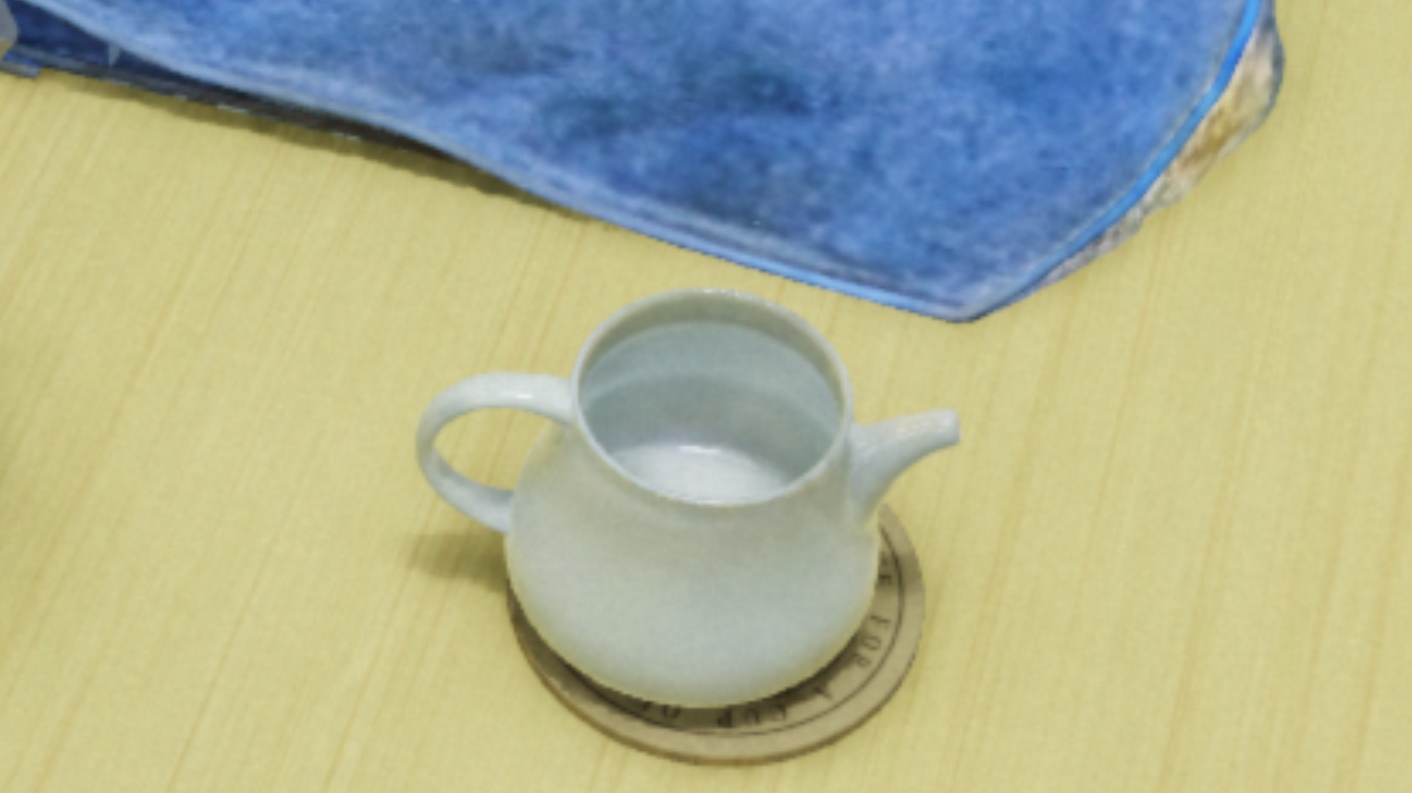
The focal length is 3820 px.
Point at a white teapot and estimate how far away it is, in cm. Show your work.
Position in the image: (719, 433)
Opposite edges: (492, 374), (870, 602)
Size in the image = sqrt((870 - 492)^2 + (602 - 374)^2) = 441 px
True size: about 10.1 cm
Depth = focal length * true size / size in the image = 3820 * 10.1 / 441 = 87.5 cm
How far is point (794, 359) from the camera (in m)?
0.862
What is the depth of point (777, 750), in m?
0.854
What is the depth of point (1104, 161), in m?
0.977
